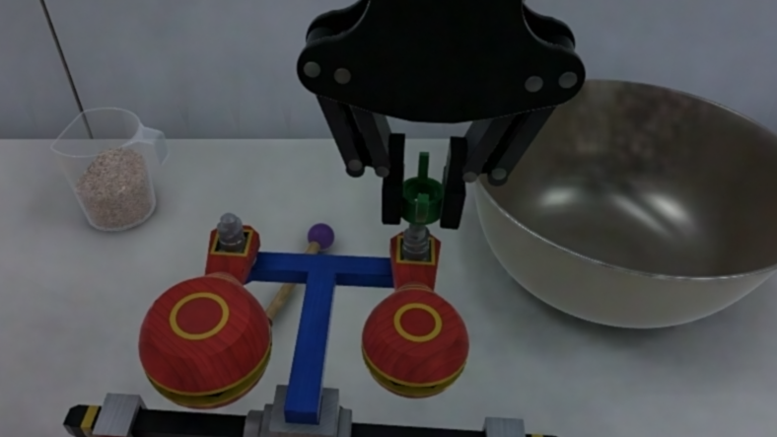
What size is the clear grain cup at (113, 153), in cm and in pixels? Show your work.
Actual span ≈ 9.9 cm
Endpoints: (90, 109), (146, 217)
Span in pixels = √((146 - 90)² + (217 - 109)²) = 122 px
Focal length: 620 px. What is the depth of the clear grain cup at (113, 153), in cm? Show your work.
Distance = focal length · actual span / span in pixels = 620 · 9.9 / 122 = 50.3 cm
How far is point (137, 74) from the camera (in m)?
0.575
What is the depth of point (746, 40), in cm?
53.1
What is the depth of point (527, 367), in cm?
40.6
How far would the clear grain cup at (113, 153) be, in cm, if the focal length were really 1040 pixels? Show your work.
Distance = focal length · actual span / span in pixels = 1040 · 9.9 / 122 = 84.4 cm
